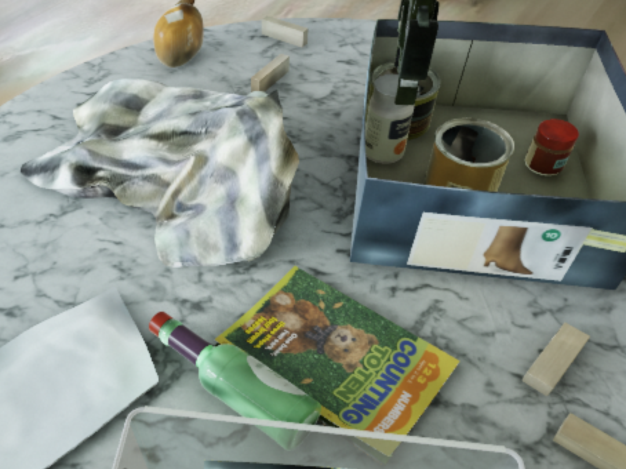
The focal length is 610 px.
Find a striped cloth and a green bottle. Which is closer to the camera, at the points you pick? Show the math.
Striped cloth: pixel (185, 148), depth ≈ 72.4 cm
Green bottle: pixel (215, 366), depth ≈ 52.8 cm
Compare the depths: 52.8 < 72.4
Closer: green bottle
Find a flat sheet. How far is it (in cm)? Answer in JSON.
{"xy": [6, 444], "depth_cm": 52.4}
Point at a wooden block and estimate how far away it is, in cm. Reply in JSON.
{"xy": [611, 460], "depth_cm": 49.5}
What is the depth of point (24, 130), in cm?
82.6
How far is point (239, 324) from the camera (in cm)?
59.8
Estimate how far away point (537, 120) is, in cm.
80.1
